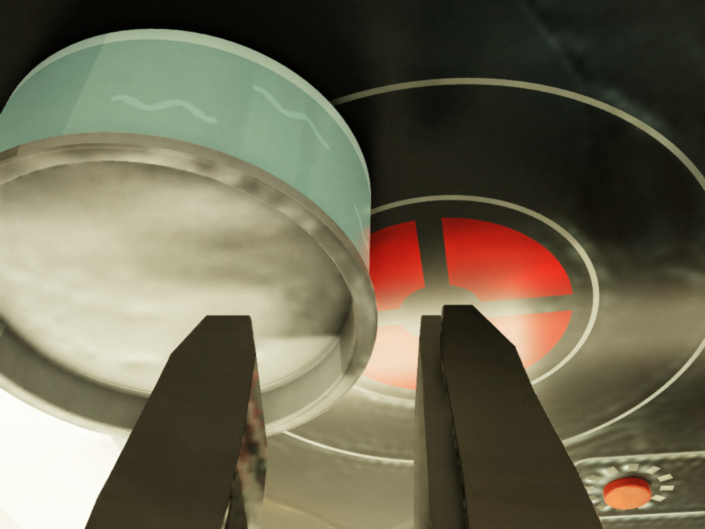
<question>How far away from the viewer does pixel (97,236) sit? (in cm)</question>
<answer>12.3</answer>
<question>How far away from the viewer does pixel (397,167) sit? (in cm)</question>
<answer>14.1</answer>
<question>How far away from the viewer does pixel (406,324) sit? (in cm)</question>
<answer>16.9</answer>
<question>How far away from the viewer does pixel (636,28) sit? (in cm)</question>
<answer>12.2</answer>
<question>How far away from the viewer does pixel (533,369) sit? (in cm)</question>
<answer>17.8</answer>
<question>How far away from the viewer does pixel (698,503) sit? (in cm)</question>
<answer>21.4</answer>
